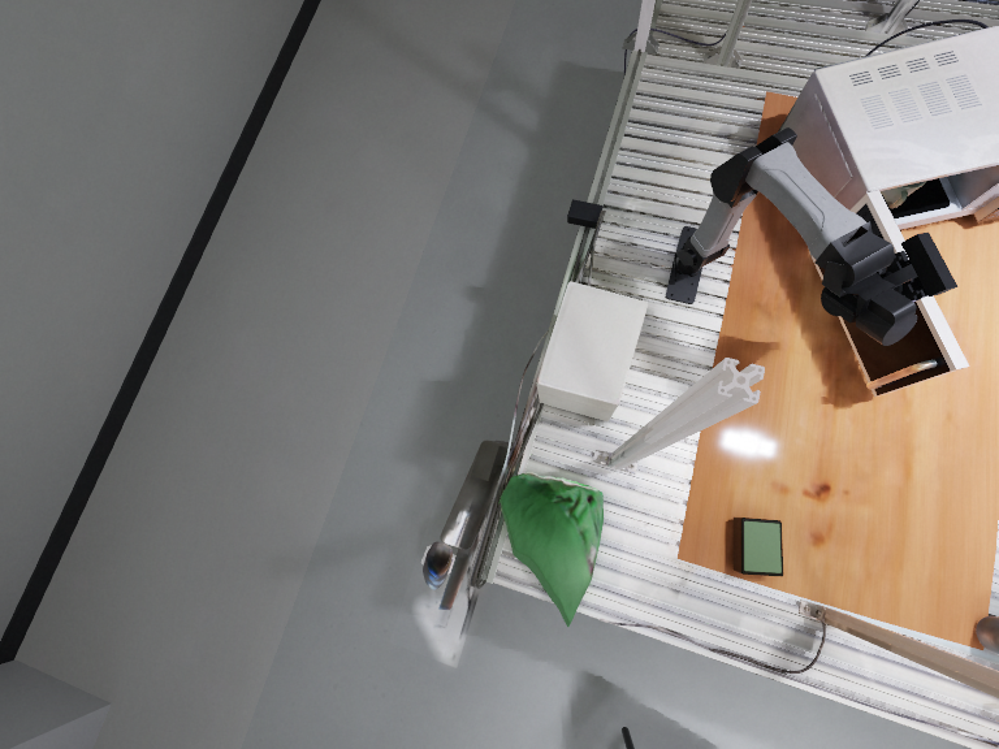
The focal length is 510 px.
<question>Could a parallel gripper set to 0.23 m close around the white box? Format: JSON</question>
<answer>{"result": true}</answer>
<question>How long is the white box, measured along its longest visible side? Use meters. Format: JSON</question>
<answer>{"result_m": 0.286}</answer>
